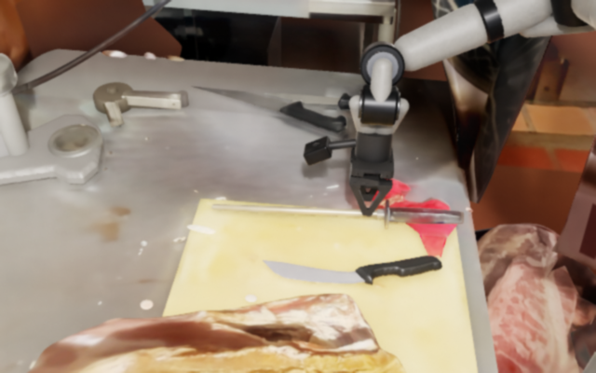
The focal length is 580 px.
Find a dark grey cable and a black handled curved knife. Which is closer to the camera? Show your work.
Dark grey cable: pixel (137, 22), depth: about 133.0 cm
Black handled curved knife: pixel (425, 266), depth: about 89.7 cm
Depths: 89.7 < 133.0
Closer: black handled curved knife
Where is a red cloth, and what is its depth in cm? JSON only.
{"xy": [436, 236], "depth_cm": 96.1}
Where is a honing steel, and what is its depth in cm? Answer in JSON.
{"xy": [404, 212], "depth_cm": 96.5}
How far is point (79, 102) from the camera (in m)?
1.304
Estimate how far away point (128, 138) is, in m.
1.204
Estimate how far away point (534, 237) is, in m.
1.554
